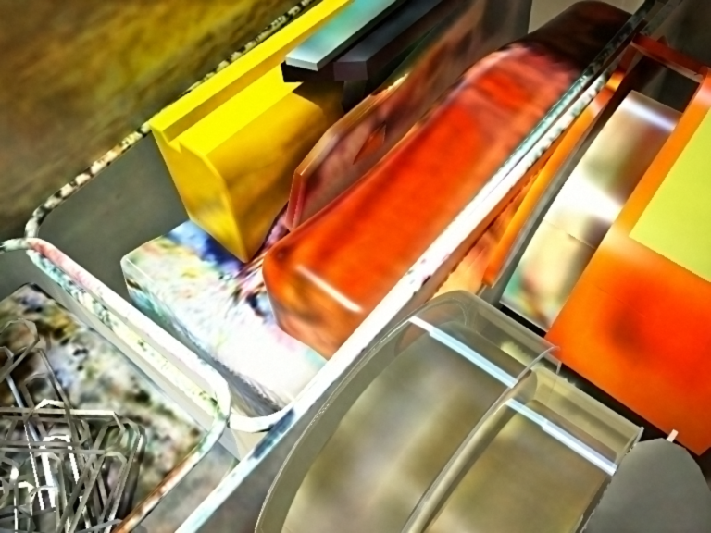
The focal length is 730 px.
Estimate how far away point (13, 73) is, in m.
0.14
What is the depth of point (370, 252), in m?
0.15
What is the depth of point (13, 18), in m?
0.13
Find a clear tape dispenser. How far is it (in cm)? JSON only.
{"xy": [448, 341], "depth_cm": 11.6}
